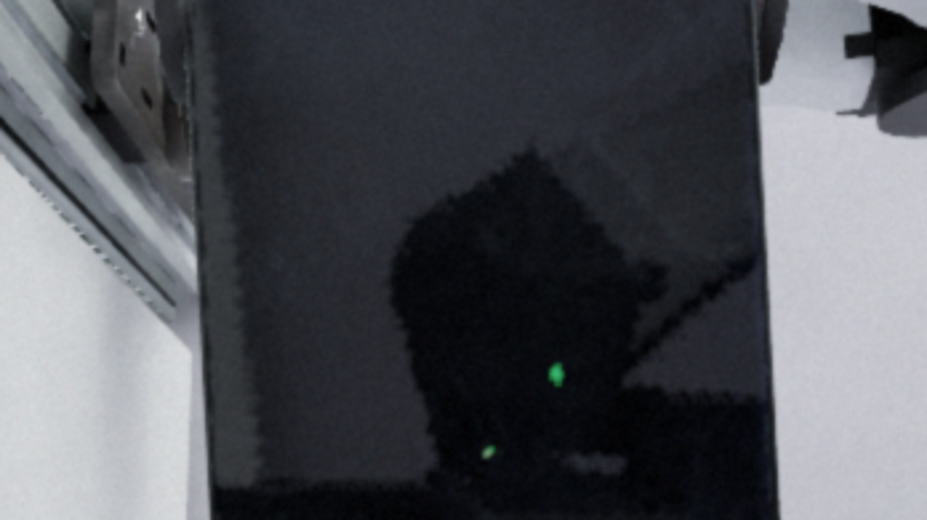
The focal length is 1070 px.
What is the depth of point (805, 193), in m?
0.739
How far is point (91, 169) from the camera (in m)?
0.512
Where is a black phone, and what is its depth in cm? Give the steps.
Pixel: (491, 78)
Edge pixels: (205, 413), (775, 384)
Span in the image = sqrt((775 - 205)**2 + (413 - 384)**2) = 571 px
Physical span ~ 7.1 cm
Distance = focal length * physical span / span in the image = 1070 * 7.1 / 571 = 13.3 cm
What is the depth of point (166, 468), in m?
0.629
